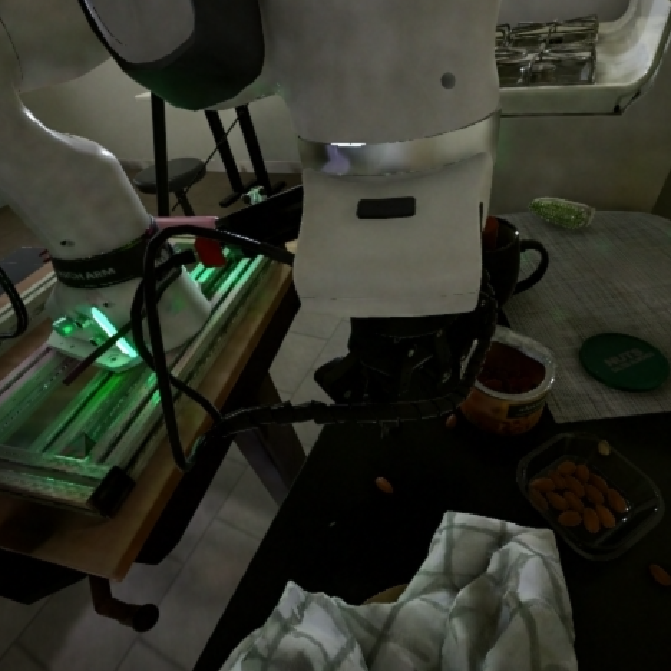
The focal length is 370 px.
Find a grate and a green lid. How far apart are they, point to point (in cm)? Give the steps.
Grate: pixel (569, 23), depth ≈ 93.3 cm
Green lid: pixel (607, 362), depth ≈ 41.4 cm
Gap across the image ≈ 86.0 cm
Depth gap = 93.3 - 41.4 = 51.9 cm
Distance = √(gap across the image² + depth gap²) = √(86.0² + 51.9²) = 100.4 cm
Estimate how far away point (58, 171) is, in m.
0.342
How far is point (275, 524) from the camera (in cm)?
34.1
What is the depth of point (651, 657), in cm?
24.9
